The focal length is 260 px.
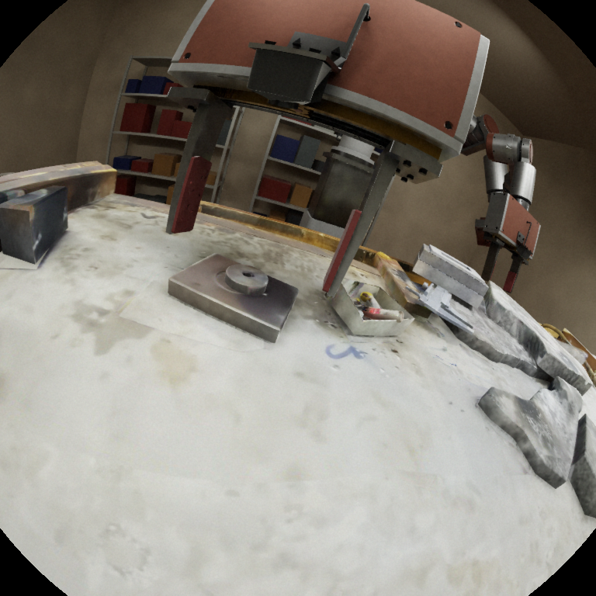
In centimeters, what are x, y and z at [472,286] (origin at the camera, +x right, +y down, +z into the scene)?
(20.1, -1.3, 25.2)

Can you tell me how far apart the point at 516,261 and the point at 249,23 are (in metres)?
0.592

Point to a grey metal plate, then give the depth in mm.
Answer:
[264,296], 144 mm

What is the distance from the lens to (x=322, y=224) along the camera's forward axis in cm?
72.8

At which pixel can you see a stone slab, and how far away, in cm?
(511,310), 25.3 cm

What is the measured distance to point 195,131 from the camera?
10.7cm

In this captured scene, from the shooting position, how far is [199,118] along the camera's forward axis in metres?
0.104

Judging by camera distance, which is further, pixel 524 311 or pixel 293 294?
pixel 524 311

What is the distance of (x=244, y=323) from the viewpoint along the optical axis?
0.126 metres

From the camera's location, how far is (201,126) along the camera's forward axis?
10.6cm

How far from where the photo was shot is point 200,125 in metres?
0.105

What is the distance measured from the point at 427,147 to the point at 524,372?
28.0 centimetres

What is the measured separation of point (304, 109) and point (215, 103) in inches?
1.92

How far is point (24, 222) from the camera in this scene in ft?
0.257

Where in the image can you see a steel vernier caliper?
(438, 301)

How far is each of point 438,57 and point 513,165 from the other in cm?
54.1

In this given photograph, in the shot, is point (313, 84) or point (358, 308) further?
point (358, 308)

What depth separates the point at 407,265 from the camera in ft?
2.002

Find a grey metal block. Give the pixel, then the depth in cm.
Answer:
(469,290), 25.5 cm

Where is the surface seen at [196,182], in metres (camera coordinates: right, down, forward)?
(-0.056, -0.063, 0.126)

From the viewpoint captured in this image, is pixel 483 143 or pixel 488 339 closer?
pixel 488 339
